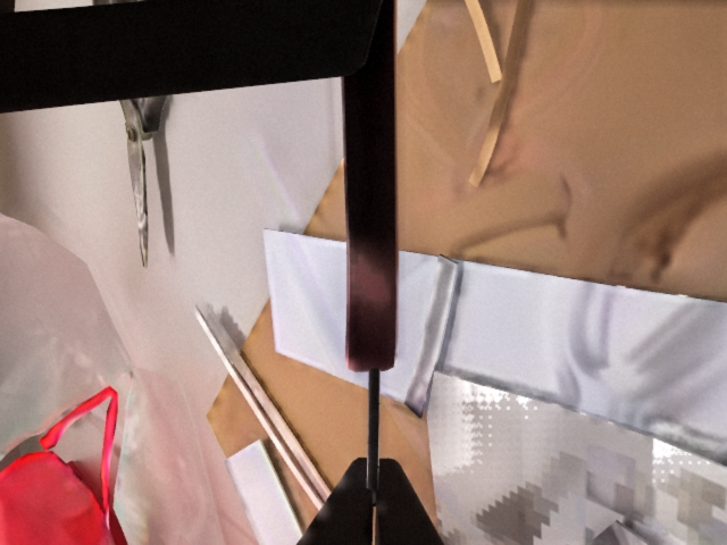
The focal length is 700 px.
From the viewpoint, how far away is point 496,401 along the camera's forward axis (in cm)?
26.1

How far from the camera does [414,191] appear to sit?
0.907 feet

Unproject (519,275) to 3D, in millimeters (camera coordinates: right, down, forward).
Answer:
(54, 1, 243)

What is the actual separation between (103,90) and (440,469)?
0.819ft

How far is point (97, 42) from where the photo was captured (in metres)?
0.07

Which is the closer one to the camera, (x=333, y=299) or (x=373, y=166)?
(x=373, y=166)

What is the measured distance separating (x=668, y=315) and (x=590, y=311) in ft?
0.09

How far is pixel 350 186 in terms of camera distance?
0.09 m

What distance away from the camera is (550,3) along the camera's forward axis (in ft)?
0.70

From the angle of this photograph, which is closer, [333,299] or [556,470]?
[556,470]

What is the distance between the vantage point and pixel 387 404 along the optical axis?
1.049 feet

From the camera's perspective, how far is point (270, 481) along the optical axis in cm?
42.3

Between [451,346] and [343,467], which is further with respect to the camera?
[343,467]

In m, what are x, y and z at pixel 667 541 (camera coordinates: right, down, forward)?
(0.094, 0.083, 0.217)

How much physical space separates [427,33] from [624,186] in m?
0.09

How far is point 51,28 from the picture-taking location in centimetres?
7.3

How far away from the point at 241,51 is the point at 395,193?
0.03 meters
